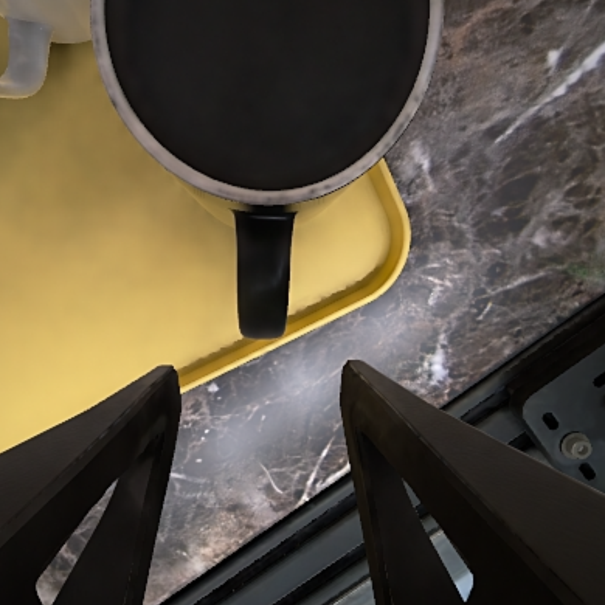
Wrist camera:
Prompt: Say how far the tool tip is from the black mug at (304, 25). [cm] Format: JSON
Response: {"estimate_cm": 8.9}

